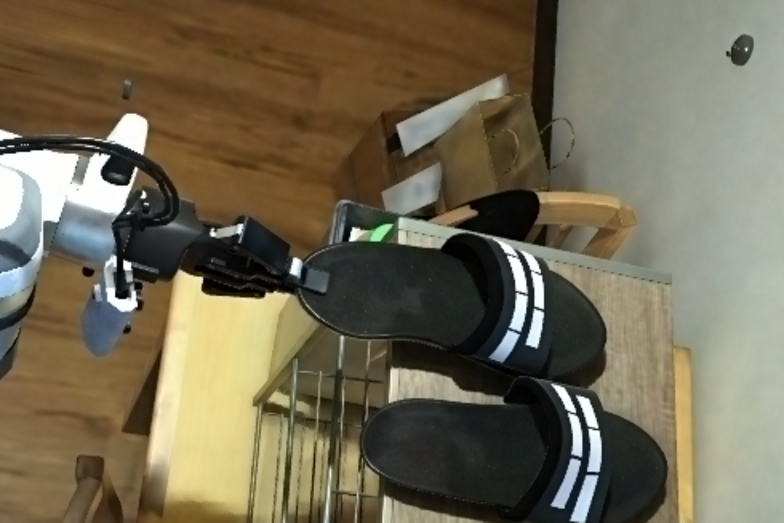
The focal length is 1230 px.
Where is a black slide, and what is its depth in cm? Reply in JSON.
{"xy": [456, 312], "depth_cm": 112.2}
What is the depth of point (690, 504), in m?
1.92
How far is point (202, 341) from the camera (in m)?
1.72
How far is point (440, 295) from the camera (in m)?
1.12
